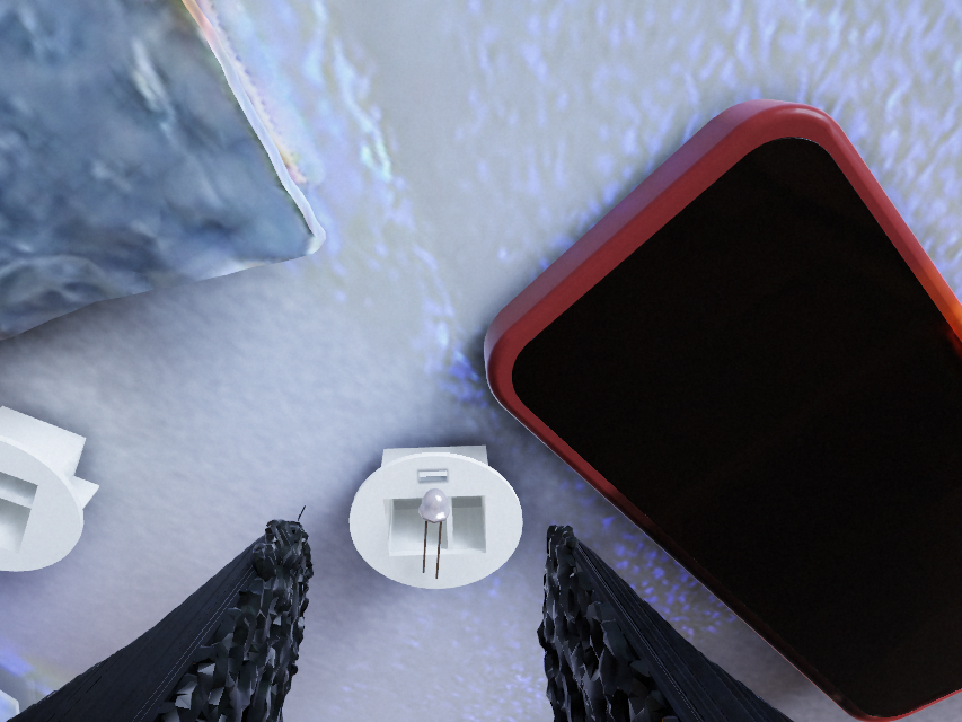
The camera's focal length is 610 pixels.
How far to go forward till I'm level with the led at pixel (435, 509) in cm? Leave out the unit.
0.8

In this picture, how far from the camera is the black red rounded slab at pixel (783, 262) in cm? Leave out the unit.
9.1

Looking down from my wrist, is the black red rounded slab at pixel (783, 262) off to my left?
no

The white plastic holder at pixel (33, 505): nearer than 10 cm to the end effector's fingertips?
yes

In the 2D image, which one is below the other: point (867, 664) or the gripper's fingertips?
point (867, 664)

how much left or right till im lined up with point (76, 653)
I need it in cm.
left: 9.0

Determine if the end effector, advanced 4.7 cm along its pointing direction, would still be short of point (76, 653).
no

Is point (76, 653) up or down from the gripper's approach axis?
down

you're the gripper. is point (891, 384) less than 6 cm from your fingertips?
no

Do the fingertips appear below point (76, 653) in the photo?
no

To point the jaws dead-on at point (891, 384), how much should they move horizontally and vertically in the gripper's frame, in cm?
right: 7.7 and up: 2.4

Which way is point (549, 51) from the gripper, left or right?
right

